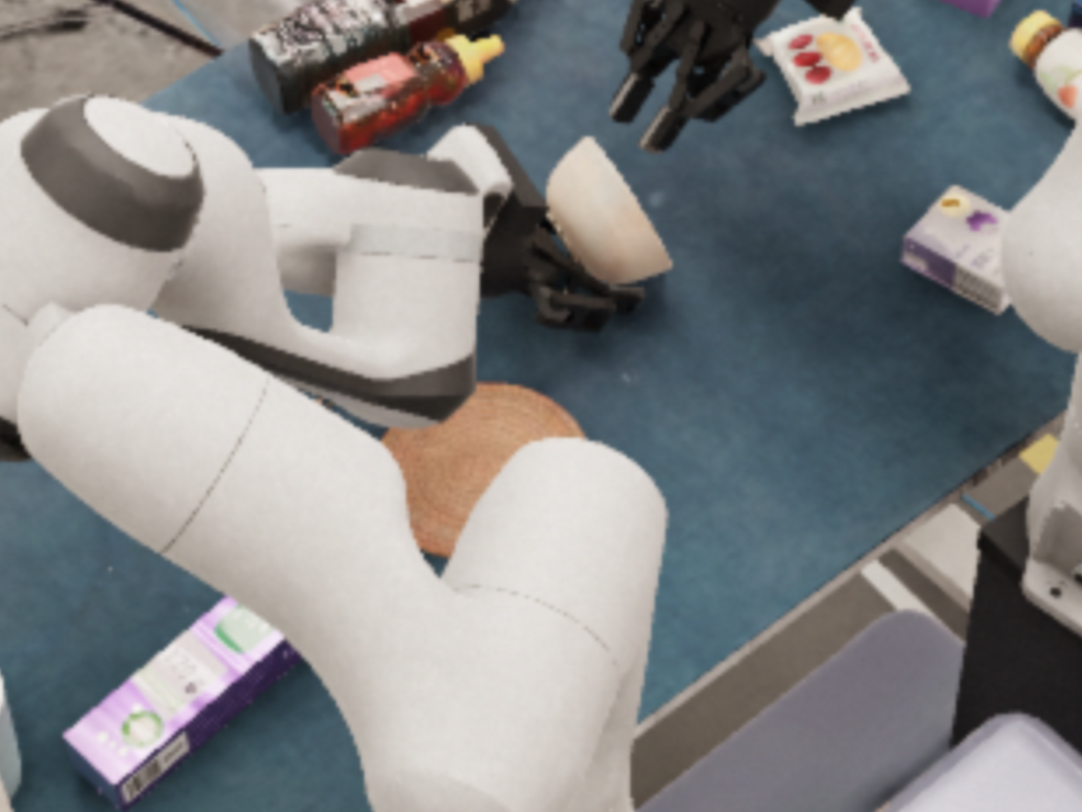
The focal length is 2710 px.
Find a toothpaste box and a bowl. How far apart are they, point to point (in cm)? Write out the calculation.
Toothpaste box: pixel (124, 726), depth ≈ 179.4 cm
Bowl: pixel (583, 180), depth ≈ 196.5 cm
Gap across the image ≈ 48.4 cm
Depth gap = 196.5 - 179.4 = 17.1 cm
Total distance = √(gap across the image² + depth gap²) = √(48.4² + 17.1²) = 51.3 cm
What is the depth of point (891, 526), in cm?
189.8
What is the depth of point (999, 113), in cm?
213.8
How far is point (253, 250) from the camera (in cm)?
163.1
